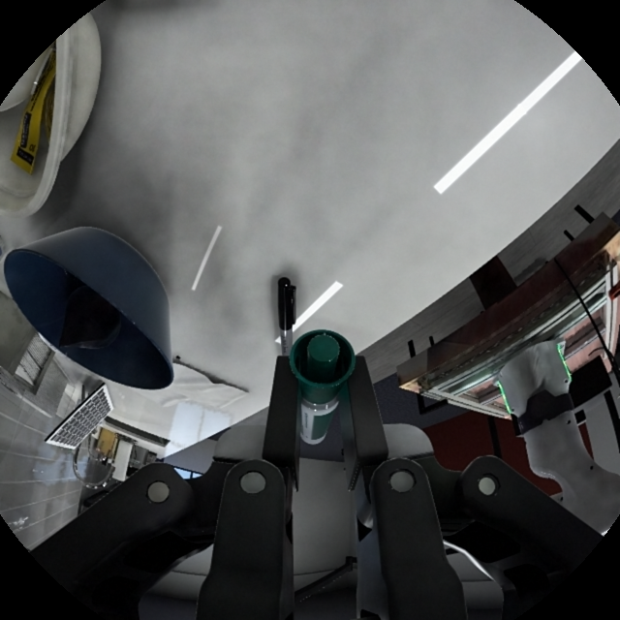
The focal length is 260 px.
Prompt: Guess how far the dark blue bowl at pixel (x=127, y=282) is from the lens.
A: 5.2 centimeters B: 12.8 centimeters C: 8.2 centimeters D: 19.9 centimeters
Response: B

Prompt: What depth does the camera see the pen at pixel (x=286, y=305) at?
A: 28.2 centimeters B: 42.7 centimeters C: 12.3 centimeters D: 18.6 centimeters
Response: D

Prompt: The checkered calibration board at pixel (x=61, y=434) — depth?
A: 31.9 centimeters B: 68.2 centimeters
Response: A

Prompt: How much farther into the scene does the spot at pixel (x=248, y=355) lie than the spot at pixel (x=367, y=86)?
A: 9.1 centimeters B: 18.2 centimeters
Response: B

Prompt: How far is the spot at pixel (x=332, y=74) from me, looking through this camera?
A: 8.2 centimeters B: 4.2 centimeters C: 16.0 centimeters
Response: A

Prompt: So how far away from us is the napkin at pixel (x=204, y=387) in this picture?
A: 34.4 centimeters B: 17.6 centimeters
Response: A

